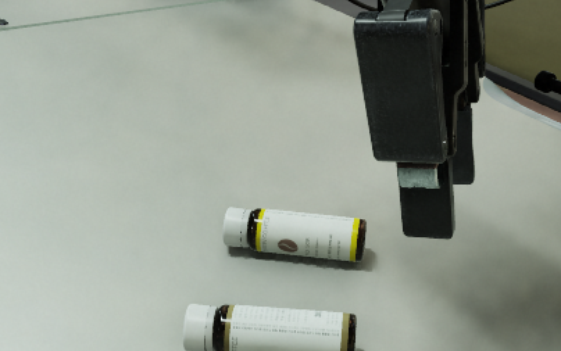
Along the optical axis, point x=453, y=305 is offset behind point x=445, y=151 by eleven centimetres.
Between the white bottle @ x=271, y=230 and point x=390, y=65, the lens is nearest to point x=390, y=65.
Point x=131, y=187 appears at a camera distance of fifty-three centimetres.
